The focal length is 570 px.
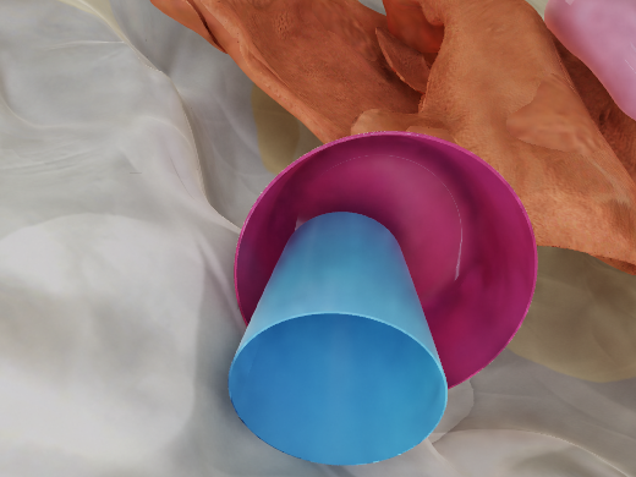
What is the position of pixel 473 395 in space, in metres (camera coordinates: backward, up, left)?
(-0.406, -0.111, -0.110)

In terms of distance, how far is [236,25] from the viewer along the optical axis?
0.326 m

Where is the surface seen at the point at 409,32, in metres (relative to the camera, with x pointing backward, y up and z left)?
(-0.442, 0.156, -0.069)

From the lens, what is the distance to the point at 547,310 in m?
0.479

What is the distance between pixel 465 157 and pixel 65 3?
229 mm

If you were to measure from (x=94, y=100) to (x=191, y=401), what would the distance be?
16.4 centimetres

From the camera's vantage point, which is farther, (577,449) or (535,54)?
(535,54)

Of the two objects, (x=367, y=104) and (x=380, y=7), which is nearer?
(x=367, y=104)

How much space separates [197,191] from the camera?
0.946 feet

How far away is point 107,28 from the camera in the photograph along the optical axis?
1.026ft

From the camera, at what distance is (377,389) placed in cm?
24.0

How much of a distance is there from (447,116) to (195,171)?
15.5 cm

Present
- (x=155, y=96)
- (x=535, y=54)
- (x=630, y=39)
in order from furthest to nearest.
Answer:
(x=535, y=54)
(x=630, y=39)
(x=155, y=96)

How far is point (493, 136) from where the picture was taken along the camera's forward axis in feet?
1.086

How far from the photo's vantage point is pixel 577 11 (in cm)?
35.6

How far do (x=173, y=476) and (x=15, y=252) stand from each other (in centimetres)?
9.6

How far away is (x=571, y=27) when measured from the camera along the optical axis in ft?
1.184

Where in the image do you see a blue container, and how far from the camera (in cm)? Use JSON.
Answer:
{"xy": [341, 398], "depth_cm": 24.2}

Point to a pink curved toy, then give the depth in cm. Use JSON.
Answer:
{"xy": [601, 37], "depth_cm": 34.3}
